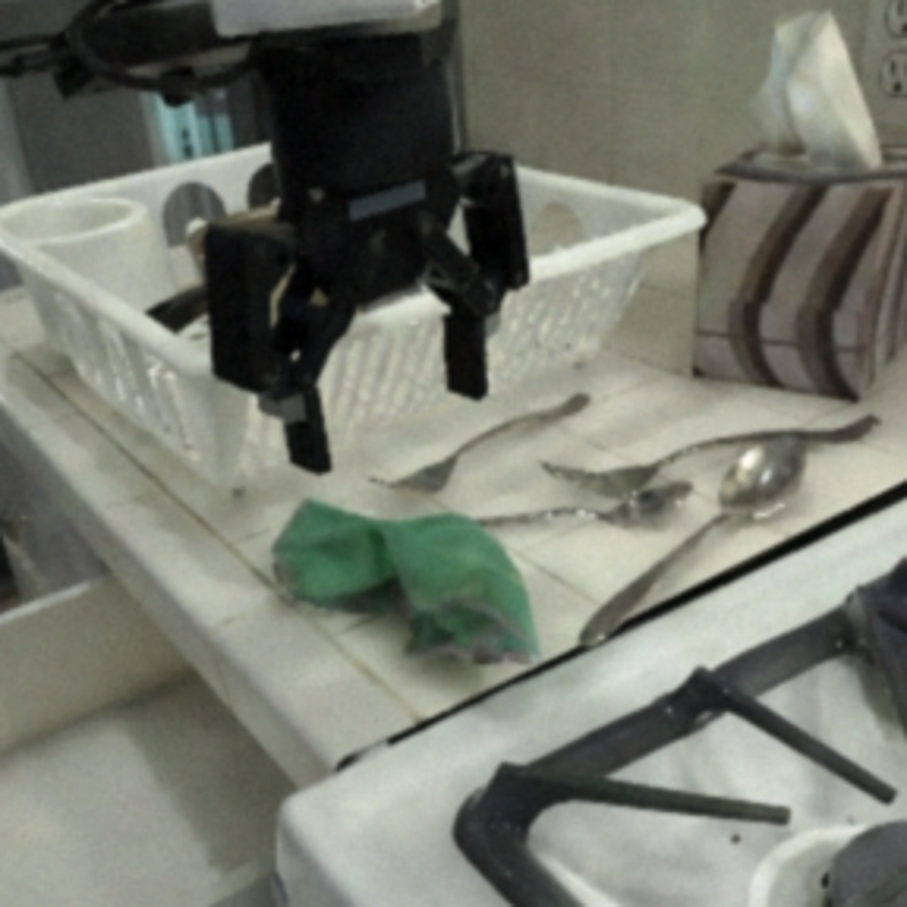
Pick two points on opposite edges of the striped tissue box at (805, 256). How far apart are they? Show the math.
Real size ~ 13.2 cm
Endpoints: (785, 390), (819, 167)
Size in the image = sqrt((819 - 785)**2 + (390 - 167)**2) = 226 px
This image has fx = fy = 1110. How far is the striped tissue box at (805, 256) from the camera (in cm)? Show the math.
Distance = focal length * real size / size in the image = 1110 * 13.2 / 226 = 64.8 cm
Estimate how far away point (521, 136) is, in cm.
117.2
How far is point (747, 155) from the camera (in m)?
0.702
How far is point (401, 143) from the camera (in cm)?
39.5
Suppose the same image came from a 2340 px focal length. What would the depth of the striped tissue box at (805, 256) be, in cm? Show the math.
Distance = focal length * real size / size in the image = 2340 * 13.2 / 226 = 136.7 cm
